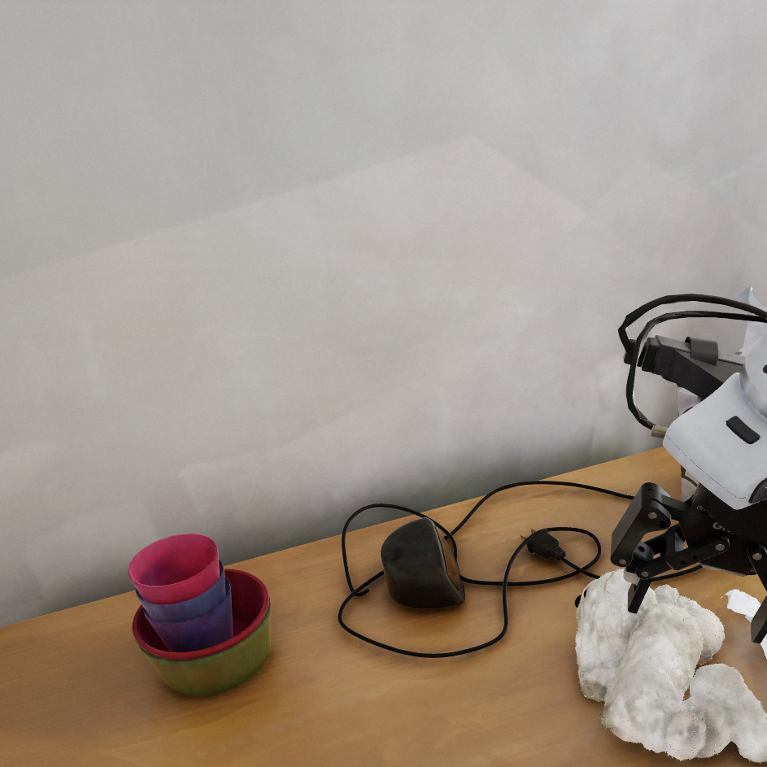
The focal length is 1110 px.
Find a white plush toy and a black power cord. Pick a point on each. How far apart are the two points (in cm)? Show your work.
White plush toy: at (639, 651), depth ~ 80.0 cm
Black power cord: at (541, 546), depth ~ 101.2 cm
Gap across the image ~ 8.5 cm
Depth gap = 101.2 - 80.0 = 21.2 cm
Distance = sqrt(gap across the image**2 + depth gap**2) = sqrt(8.5**2 + 21.2**2) = 22.8 cm
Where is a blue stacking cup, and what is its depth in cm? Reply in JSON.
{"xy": [166, 613], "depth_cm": 90.3}
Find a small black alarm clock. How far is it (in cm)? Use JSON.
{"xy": [428, 553], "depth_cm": 98.1}
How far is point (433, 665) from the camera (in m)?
0.922
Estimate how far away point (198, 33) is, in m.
0.852
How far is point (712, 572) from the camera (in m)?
0.967
